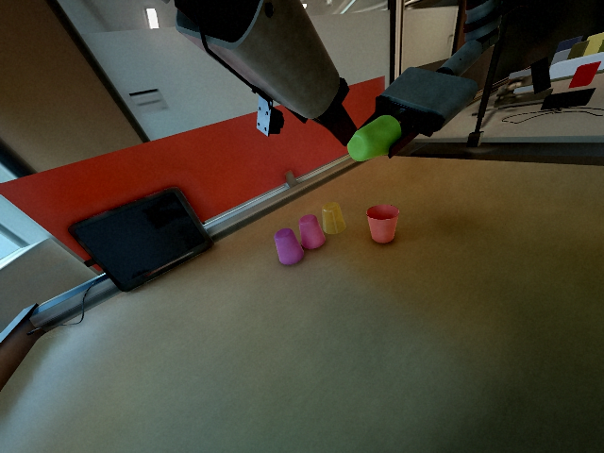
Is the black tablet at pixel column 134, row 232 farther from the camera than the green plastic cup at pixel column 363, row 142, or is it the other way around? black tablet
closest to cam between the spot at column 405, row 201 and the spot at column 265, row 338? spot at column 265, row 338
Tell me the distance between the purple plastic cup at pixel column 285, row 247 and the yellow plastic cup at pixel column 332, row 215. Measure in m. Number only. 0.171
